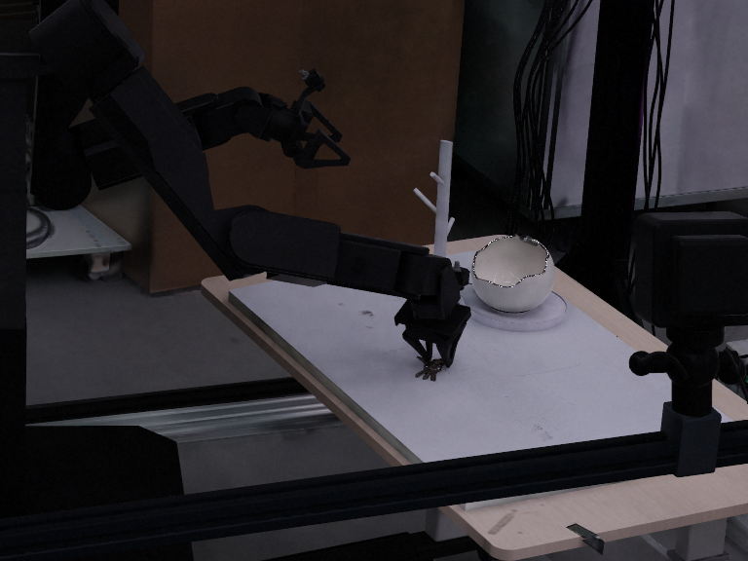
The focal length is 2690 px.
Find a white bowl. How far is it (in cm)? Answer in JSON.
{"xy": [503, 281], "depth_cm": 436.5}
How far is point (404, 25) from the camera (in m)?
5.818
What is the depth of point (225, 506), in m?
2.880
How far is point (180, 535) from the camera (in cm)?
287.2
